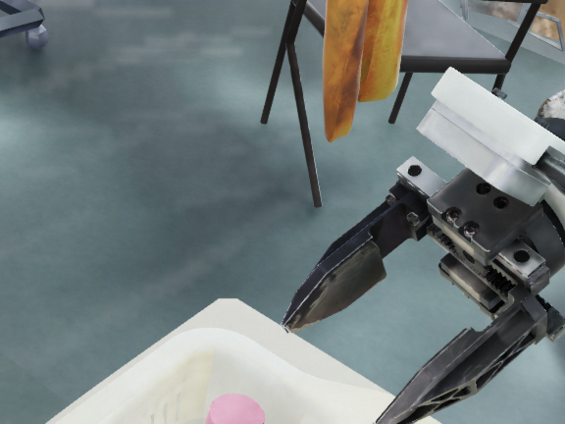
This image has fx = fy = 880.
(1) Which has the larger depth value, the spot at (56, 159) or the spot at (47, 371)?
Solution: The spot at (56, 159).
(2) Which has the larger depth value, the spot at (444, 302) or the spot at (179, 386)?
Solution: The spot at (444, 302).
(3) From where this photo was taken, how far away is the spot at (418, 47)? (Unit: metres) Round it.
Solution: Around 2.2 m.
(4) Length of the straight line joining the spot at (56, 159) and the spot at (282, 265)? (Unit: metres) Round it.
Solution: Around 0.6 m.
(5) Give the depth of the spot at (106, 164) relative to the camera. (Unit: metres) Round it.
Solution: Around 2.2 m.
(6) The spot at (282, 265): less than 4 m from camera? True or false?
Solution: True.
